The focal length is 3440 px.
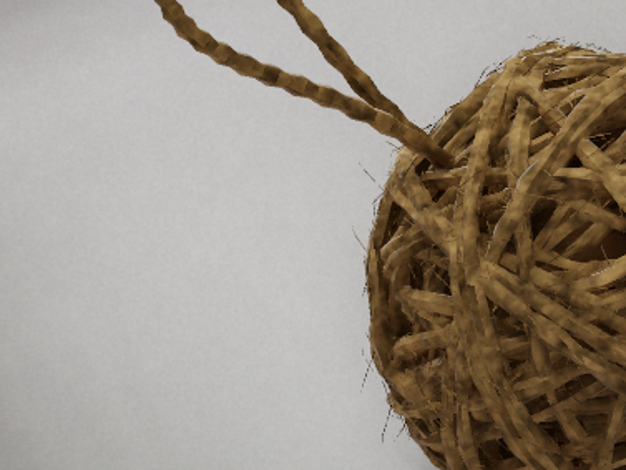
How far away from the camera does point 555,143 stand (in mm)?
359

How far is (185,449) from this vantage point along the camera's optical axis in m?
0.41

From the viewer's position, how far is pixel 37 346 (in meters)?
0.42

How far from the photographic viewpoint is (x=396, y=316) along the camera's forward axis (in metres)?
0.37

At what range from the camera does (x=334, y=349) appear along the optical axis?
412 mm

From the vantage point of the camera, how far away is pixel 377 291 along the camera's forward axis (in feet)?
1.22

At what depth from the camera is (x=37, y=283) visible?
42.6 cm

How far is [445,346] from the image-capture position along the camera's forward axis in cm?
36.3

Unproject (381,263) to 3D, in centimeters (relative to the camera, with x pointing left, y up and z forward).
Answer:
(-0.7, -0.3, 37.2)

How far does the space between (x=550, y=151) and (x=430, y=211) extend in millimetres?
15

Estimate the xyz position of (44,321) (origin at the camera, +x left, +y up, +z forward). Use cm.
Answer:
(3.3, -1.1, 42.3)

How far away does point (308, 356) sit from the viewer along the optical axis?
41.2cm

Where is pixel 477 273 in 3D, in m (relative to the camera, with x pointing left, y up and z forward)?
(-0.017, -0.004, 0.357)
